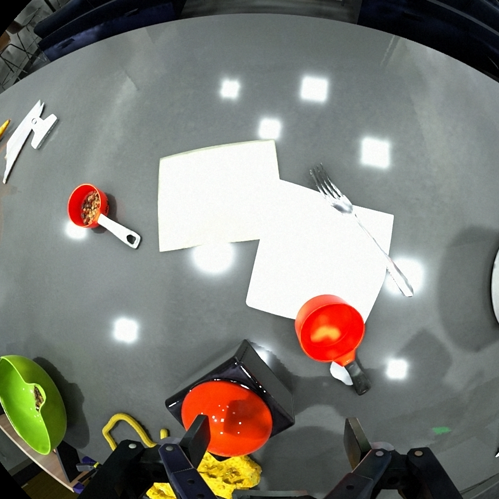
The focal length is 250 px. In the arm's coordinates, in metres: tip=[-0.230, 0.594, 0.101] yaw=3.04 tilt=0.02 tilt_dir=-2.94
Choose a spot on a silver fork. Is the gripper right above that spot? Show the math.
Silver fork: pixel (340, 204)
Going straight down, the gripper lands at: (279, 357)
Error right in the image: about 0.074 m
Error up in the image: about 0.189 m
Image right, in the arm's axes = (cos(yaw), sin(yaw)) = (cos(3.04), sin(3.04)) = (-0.995, 0.101)
Image up, in the arm's axes = (-sin(yaw), cos(yaw)) = (-0.101, -0.995)
Move = error right * image right + error up * image up = 0.074 * (-0.995, 0.101) + 0.189 * (-0.101, -0.995) = (-0.093, -0.181) m
Target = tip + move = (-0.230, 0.594) + (-0.093, -0.181) = (-0.323, 0.413) m
Distance to move = sqrt((-0.093)^2 + (-0.181)^2) = 0.203 m
Lined up (within 0.02 m)? 0.203 >= 0.02, so no
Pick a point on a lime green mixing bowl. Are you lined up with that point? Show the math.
Lime green mixing bowl: pixel (41, 376)
Going straight down, the gripper lands at: (279, 357)
Error right in the image: about -0.392 m
Error up in the image: about -0.084 m
Image right, in the arm's axes = (cos(yaw), sin(yaw)) = (cos(3.04), sin(3.04)) = (-0.995, 0.101)
Image up, in the arm's axes = (-sin(yaw), cos(yaw)) = (-0.101, -0.995)
Move = error right * image right + error up * image up = -0.392 * (-0.995, 0.101) + (-0.084) * (-0.101, -0.995) = (0.399, 0.044) m
Target = tip + move = (-0.230, 0.594) + (0.399, 0.044) = (0.169, 0.638) m
Distance to move = sqrt(0.399^2 + 0.044^2) = 0.401 m
Lined up (within 0.02 m)? 0.401 >= 0.02, so no
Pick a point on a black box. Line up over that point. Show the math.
Black box: pixel (235, 423)
Going straight down, the gripper lands at: (279, 357)
Error right in the image: about -0.037 m
Error up in the image: about -0.026 m
Image right, in the arm's axes = (cos(yaw), sin(yaw)) = (cos(3.04), sin(3.04)) = (-0.995, 0.101)
Image up, in the arm's axes = (-sin(yaw), cos(yaw)) = (-0.101, -0.995)
Move = error right * image right + error up * image up = -0.037 * (-0.995, 0.101) + (-0.026) * (-0.101, -0.995) = (0.039, 0.022) m
Target = tip + move = (-0.230, 0.594) + (0.039, 0.022) = (-0.191, 0.616) m
Distance to move = sqrt(0.039^2 + 0.022^2) = 0.045 m
Lined up before the move (within 0.02 m)? 0.045 >= 0.02, so no
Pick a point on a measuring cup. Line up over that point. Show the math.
Measuring cup: pixel (335, 319)
Going straight down, the gripper lands at: (279, 357)
Error right in the image: about 0.064 m
Error up in the image: about 0.049 m
Image right, in the arm's axes = (cos(yaw), sin(yaw)) = (cos(3.04), sin(3.04)) = (-0.995, 0.101)
Image up, in the arm's axes = (-sin(yaw), cos(yaw)) = (-0.101, -0.995)
Move = error right * image right + error up * image up = 0.064 * (-0.995, 0.101) + 0.049 * (-0.101, -0.995) = (-0.069, -0.042) m
Target = tip + move = (-0.230, 0.594) + (-0.069, -0.042) = (-0.299, 0.552) m
Distance to move = sqrt((-0.069)^2 + (-0.042)^2) = 0.081 m
Lined up before the move (within 0.02 m)? 0.081 >= 0.02, so no
